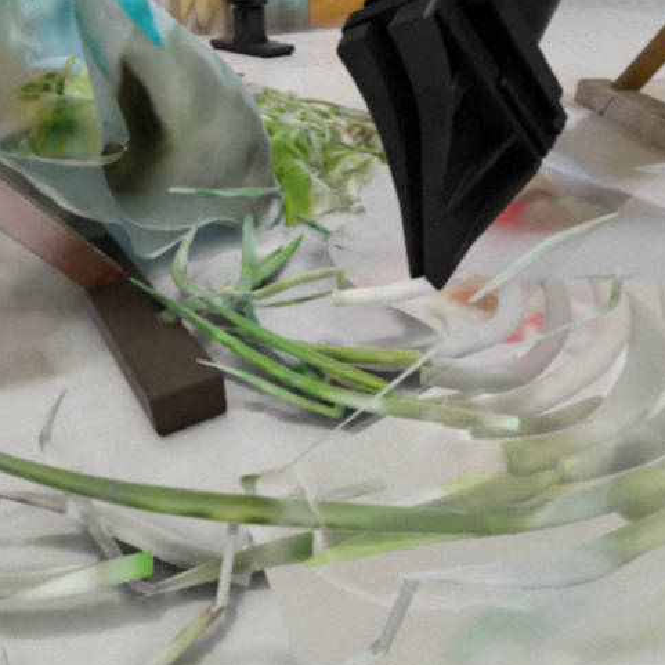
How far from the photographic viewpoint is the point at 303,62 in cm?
104.6

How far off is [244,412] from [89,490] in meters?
0.111

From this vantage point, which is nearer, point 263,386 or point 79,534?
point 79,534

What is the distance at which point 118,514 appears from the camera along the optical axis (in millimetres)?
192

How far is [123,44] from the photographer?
0.309 meters

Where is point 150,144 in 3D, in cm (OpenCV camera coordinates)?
(-10.3, -10.6, 32.8)

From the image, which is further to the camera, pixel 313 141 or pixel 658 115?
pixel 658 115

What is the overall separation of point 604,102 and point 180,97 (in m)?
0.548

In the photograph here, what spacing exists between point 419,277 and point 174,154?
0.165 metres

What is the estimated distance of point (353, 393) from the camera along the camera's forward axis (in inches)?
9.74

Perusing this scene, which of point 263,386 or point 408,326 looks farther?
point 408,326

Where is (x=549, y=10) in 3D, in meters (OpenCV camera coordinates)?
(0.101, -0.151, 0.283)

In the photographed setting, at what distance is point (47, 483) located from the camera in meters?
0.153

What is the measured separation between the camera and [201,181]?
0.371 m

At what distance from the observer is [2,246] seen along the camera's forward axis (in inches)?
16.26

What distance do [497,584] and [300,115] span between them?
1.650 ft

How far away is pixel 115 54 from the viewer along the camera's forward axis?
0.303 m
